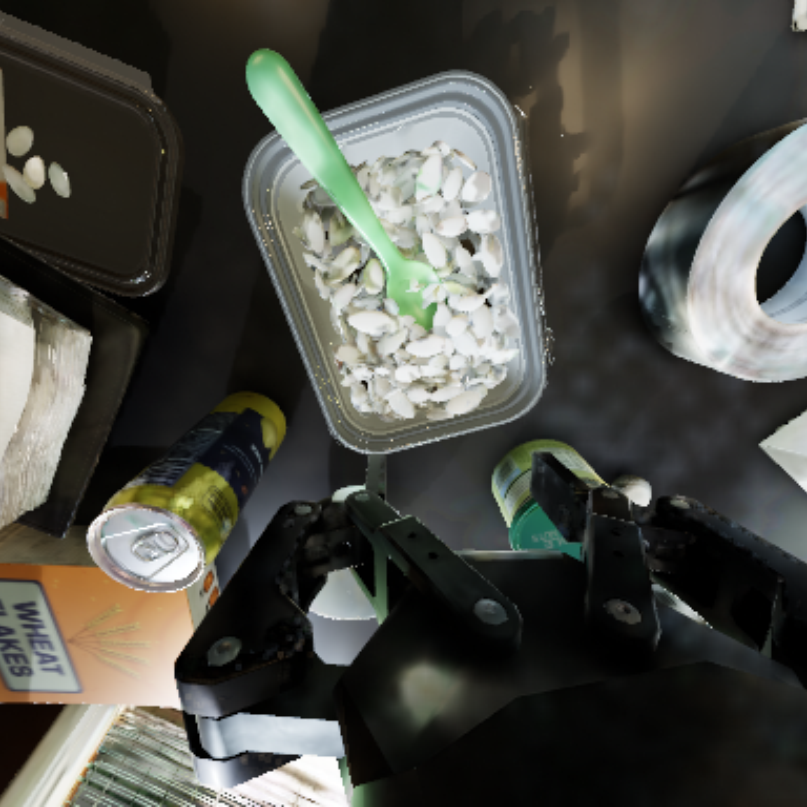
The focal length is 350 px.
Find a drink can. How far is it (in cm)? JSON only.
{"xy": [167, 532], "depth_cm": 16.5}
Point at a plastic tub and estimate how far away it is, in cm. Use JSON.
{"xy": [406, 108], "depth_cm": 17.0}
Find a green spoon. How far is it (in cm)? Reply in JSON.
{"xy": [282, 85], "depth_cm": 15.2}
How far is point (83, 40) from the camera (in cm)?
20.5
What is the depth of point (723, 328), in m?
0.225
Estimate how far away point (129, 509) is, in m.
0.162
